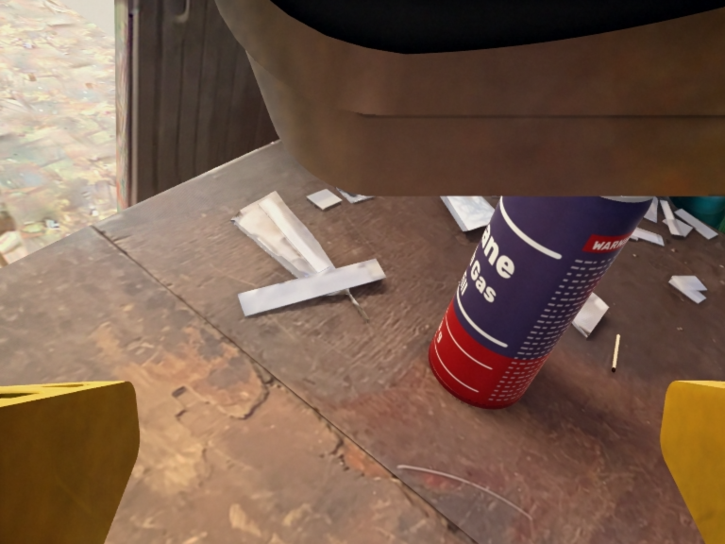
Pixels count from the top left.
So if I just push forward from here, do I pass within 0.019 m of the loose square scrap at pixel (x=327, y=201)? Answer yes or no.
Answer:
No.
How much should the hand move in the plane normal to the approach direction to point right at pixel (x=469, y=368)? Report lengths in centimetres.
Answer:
To line the gripper up with pixel (x=469, y=368) in its own frame, it should move 5.4 cm right and 10.0 cm down.
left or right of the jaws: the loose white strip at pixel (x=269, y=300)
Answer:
The loose white strip at pixel (x=269, y=300)? left.
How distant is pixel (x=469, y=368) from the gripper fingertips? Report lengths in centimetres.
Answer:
Something like 25.6 cm.
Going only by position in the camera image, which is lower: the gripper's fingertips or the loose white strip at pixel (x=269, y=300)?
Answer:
In the camera image, the gripper's fingertips appear lower than the loose white strip at pixel (x=269, y=300).
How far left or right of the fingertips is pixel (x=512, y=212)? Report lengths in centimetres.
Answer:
6.6 cm right, roughly.
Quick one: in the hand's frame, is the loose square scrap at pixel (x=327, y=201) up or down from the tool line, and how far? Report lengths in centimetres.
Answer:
The up/down move of the end effector in its own frame that lines it up with the loose square scrap at pixel (x=327, y=201) is 3.2 cm down.
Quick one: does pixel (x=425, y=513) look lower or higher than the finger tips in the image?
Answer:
Pixel (x=425, y=513) is lower in the image.
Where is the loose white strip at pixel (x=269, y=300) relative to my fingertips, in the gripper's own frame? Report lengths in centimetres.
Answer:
It's 6.4 cm left, 7.4 cm down and 27.2 cm forward.
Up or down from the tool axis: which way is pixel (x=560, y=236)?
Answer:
For pointing at pixel (x=560, y=236), the required vertical shift in the gripper's own frame is down.
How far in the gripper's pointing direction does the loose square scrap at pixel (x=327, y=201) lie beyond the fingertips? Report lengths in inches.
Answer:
14.9 in in the pointing direction.
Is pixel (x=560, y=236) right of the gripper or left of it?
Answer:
Right for pixel (x=560, y=236).
